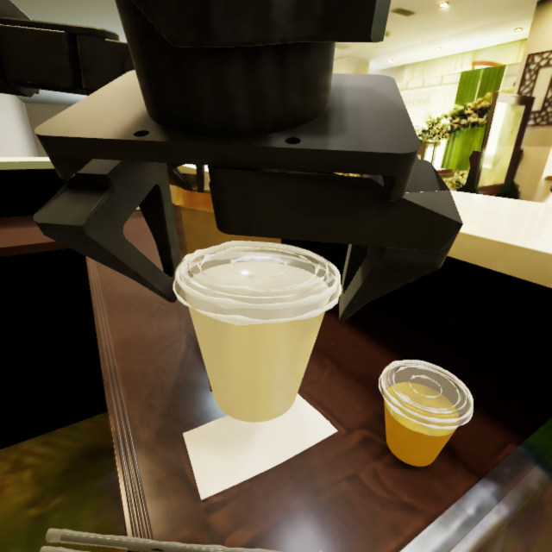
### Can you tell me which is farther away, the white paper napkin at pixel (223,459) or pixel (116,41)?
Pixel (116,41).

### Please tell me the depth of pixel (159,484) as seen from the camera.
31.3cm.

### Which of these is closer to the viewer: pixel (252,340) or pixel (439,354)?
Pixel (252,340).

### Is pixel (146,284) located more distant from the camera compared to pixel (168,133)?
Yes.

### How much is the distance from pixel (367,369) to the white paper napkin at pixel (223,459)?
24.5cm.

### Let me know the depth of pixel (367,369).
47.6cm.

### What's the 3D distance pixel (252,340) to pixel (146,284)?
5.6cm.

